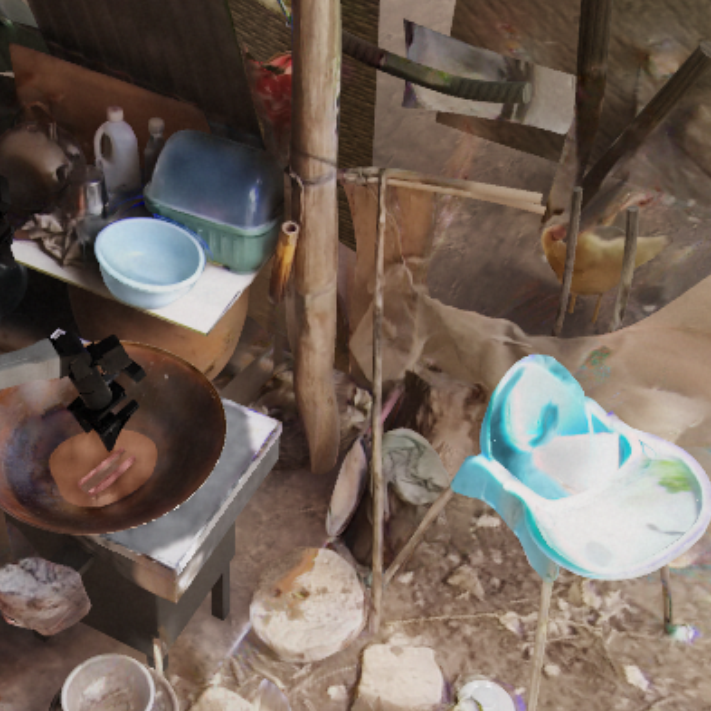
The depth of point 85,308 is 3.28 meters.
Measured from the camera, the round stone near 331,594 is 3.41 meters away.
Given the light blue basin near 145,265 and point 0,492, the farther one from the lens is the light blue basin near 145,265.
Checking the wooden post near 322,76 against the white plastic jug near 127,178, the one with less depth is the wooden post.
